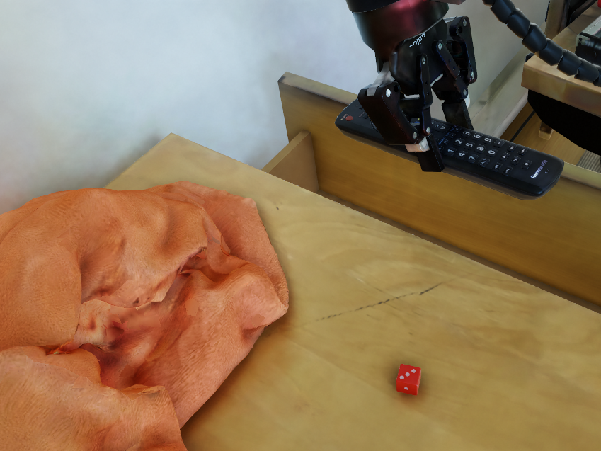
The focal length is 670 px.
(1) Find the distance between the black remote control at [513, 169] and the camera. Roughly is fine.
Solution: From where the picture was taken, the black remote control at [513, 169] is about 0.56 metres away.
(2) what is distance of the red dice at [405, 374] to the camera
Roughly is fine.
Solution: The photo places the red dice at [405, 374] at a depth of 0.47 metres.
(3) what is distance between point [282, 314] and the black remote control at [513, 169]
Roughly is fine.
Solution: The real-world distance between point [282, 314] and the black remote control at [513, 169] is approximately 0.23 metres.
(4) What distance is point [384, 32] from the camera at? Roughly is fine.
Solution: From where the picture was taken, point [384, 32] is about 0.52 metres away.
